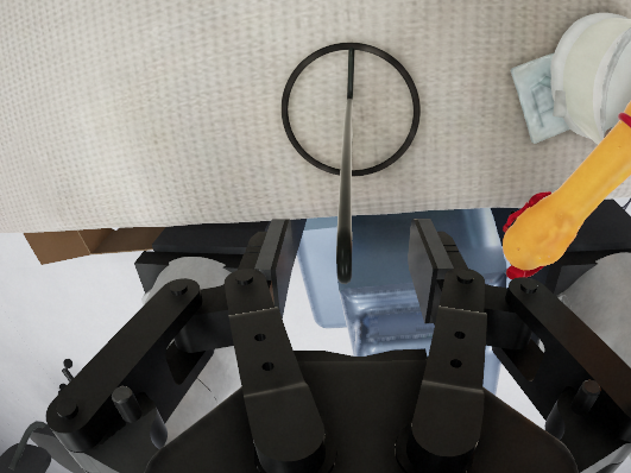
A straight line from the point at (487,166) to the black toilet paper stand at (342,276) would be 0.288 m long.
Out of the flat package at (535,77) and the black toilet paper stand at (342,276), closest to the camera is the black toilet paper stand.
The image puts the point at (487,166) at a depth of 0.370 m.
